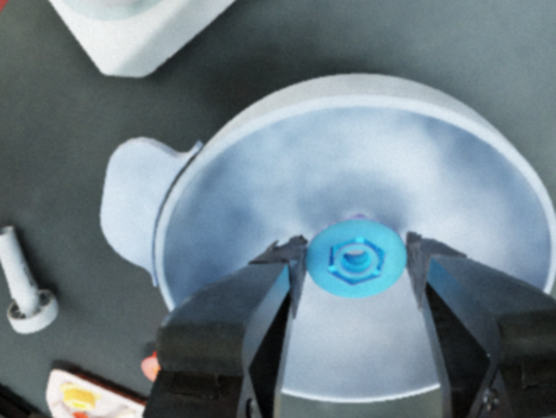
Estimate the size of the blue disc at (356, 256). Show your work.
Real size ≈ 3.6 cm
Opposite edges: (308, 273), (403, 241)
Size in the image = √((403 - 308)² + (273 - 241)²) = 100 px
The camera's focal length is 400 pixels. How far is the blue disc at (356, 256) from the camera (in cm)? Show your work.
Distance from the camera = focal length × real size / size in the image = 400 × 3.6 / 100 = 14.4 cm
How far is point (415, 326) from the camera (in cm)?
16.3
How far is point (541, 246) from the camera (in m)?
0.11
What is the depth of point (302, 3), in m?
0.11
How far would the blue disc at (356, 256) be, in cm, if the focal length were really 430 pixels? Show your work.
Distance from the camera = focal length × real size / size in the image = 430 × 3.6 / 100 = 15.5 cm
